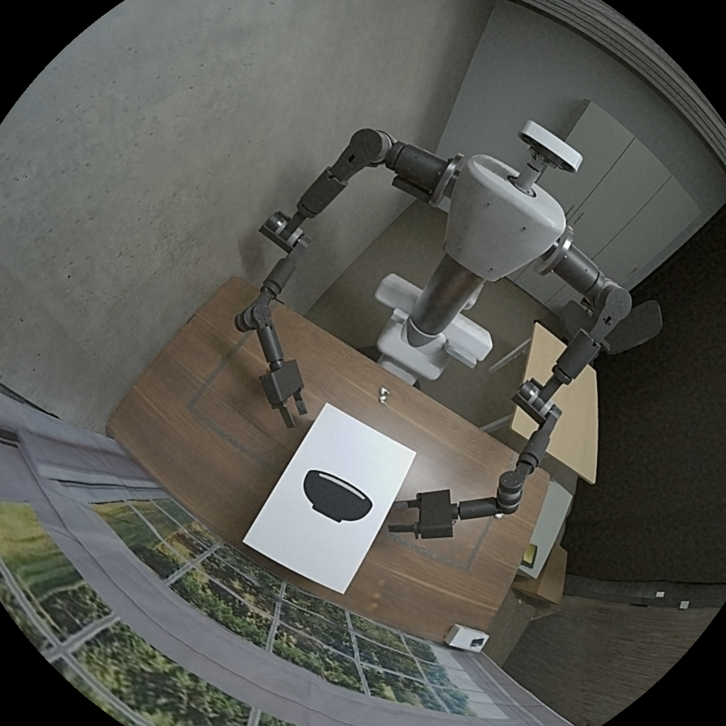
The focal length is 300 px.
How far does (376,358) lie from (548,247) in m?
1.420

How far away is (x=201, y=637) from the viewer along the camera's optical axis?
252 millimetres

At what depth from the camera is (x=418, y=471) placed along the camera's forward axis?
892mm

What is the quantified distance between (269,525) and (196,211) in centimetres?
84.5

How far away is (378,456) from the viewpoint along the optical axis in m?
0.690

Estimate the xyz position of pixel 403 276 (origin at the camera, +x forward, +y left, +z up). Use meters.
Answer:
(2.386, -0.331, 0.711)

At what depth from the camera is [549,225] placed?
21.96 inches

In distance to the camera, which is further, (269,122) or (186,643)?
(269,122)

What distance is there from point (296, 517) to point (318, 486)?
0.287 feet

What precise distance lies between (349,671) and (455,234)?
1.045 m

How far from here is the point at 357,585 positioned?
70.6 centimetres

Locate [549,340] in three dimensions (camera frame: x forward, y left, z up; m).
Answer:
(1.624, -1.172, 0.140)

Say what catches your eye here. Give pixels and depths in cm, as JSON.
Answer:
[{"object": "large white box", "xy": [356, 467], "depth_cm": 66.9}, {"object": "small white box", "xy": [475, 639], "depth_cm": 62.8}]

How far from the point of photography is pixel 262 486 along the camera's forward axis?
0.779 metres

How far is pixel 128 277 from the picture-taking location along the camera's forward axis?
59.5 cm

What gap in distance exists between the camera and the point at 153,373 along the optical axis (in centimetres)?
83.0

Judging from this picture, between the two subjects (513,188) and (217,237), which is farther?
(217,237)

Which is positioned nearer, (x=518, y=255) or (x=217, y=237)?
(x=518, y=255)
